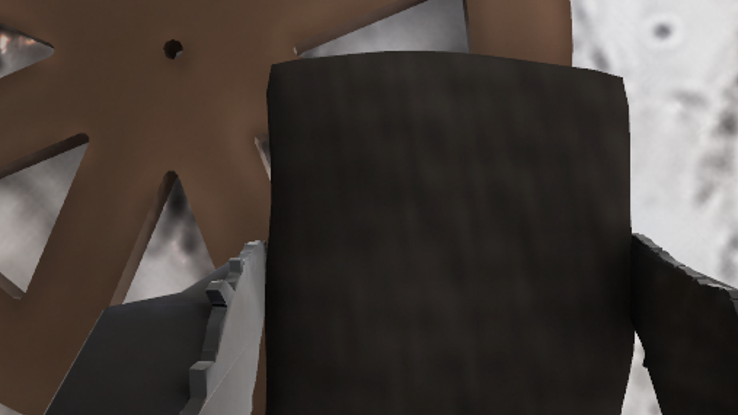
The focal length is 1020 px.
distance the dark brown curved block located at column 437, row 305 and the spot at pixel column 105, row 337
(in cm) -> 4
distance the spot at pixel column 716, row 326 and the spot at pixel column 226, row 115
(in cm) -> 9
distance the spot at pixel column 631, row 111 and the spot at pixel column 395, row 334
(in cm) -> 7
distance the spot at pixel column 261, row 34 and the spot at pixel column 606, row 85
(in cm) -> 6
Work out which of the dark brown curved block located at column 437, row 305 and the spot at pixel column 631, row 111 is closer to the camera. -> dark brown curved block located at column 437, row 305
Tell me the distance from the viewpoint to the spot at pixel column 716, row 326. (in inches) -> 4
